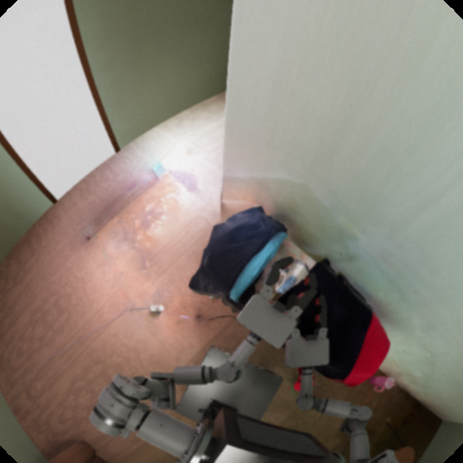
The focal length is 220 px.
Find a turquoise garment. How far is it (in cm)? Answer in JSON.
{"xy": [239, 286], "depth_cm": 87.5}
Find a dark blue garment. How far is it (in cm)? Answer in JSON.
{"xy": [222, 255], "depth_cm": 93.6}
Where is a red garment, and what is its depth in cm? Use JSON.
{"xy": [374, 346], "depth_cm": 78.7}
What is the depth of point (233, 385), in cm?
109.7
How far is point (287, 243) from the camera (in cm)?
101.4
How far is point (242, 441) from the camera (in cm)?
30.7
